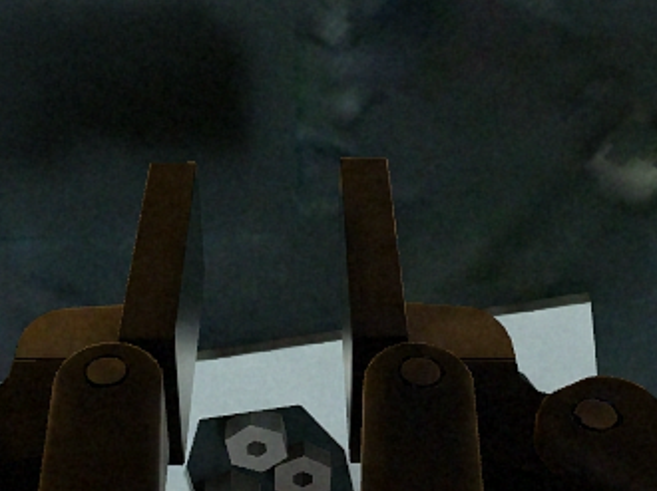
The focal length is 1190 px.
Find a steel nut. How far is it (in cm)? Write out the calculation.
Pixel: (251, 450)
Edges: (224, 440), (286, 440)
Span in pixels = 286 − 224 = 62 px
True span ≈ 1.4 cm
Distance from the camera = focal length × true span / span in pixels = 1190 × 1.4 / 62 = 26.9 cm
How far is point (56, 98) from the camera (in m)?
0.234
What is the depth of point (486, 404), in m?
0.132
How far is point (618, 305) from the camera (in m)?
0.259
